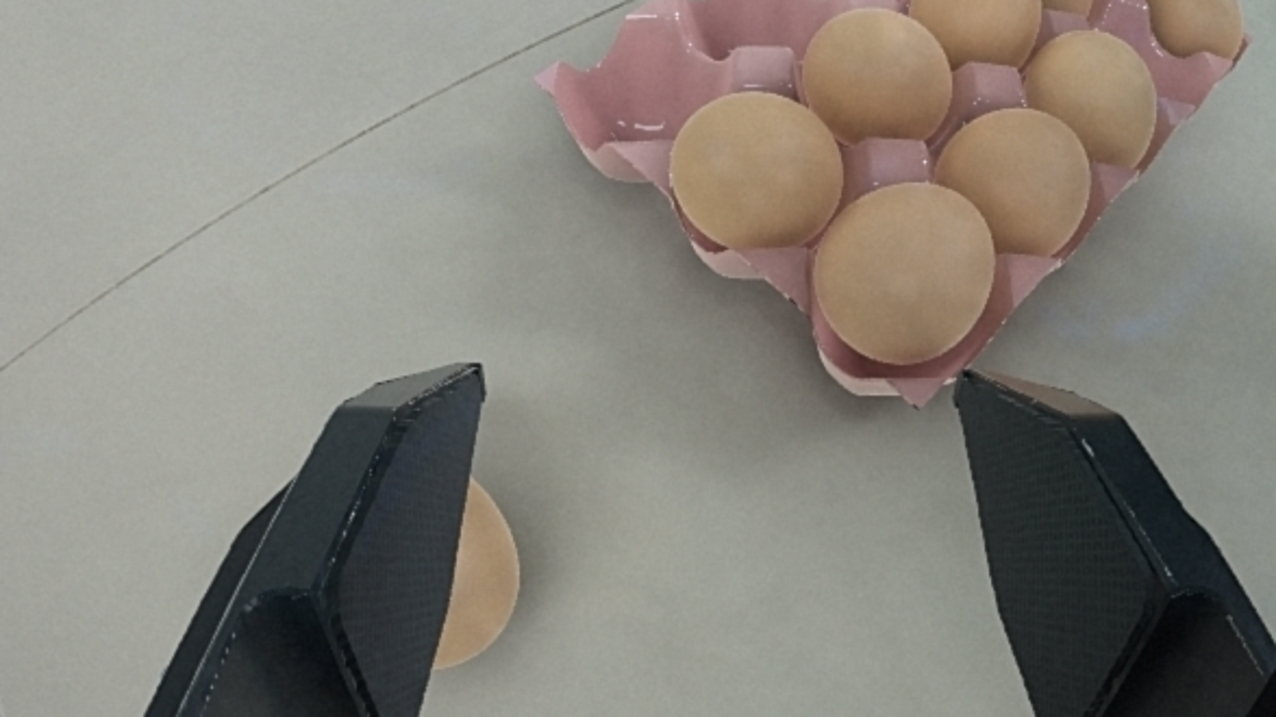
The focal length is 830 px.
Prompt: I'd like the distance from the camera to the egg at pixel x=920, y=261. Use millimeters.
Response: 170

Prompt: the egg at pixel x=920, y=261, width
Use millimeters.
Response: 44

